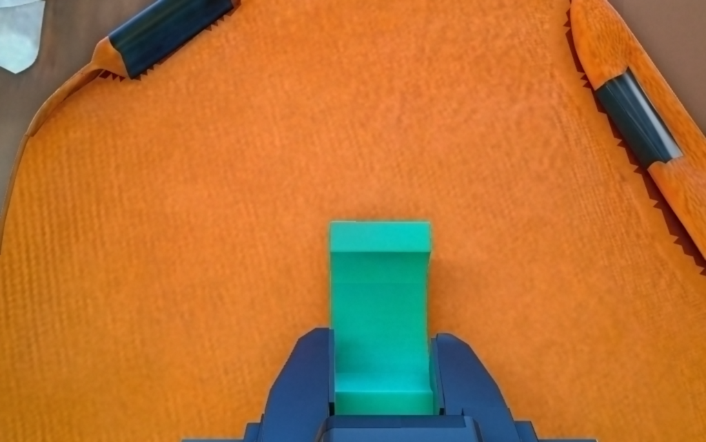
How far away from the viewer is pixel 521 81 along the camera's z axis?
0.22m

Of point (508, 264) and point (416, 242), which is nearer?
point (416, 242)

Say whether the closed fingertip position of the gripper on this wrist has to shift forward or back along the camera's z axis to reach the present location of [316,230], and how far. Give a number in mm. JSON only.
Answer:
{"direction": "forward", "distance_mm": 36}

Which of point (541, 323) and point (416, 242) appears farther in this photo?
point (541, 323)

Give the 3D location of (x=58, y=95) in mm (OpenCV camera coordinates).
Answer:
(-110, -47, 216)

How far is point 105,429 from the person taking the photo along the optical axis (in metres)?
0.20

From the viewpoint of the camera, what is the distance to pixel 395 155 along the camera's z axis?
21.6cm

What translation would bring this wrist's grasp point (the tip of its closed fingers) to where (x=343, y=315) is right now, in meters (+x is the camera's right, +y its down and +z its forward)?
(-0.011, -0.011, 0.008)

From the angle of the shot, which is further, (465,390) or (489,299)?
(489,299)

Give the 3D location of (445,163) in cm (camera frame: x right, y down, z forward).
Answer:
(3.4, -2.2, 21.6)

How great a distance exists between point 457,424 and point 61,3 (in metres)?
0.23

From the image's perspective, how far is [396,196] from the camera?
0.700 ft

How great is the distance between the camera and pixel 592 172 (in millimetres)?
214

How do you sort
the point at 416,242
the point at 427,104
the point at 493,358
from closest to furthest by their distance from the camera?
the point at 416,242 < the point at 493,358 < the point at 427,104

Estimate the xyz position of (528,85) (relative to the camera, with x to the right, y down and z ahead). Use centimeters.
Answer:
(6.7, -5.2, 22.2)

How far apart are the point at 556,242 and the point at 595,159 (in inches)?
1.40

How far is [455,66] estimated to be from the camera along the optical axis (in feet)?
0.73

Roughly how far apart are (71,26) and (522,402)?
0.22m

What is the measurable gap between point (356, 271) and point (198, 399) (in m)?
0.07

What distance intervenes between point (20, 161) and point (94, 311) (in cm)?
6.5

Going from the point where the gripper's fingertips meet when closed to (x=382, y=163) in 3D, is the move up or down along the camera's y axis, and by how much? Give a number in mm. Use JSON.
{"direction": "up", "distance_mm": 62}

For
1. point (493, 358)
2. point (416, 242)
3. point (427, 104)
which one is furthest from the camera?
point (427, 104)

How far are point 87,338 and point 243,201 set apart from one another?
0.07 meters

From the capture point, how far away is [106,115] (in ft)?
0.72

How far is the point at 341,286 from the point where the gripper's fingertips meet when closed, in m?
0.02

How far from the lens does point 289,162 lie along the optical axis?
217mm

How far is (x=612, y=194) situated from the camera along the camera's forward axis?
212 mm
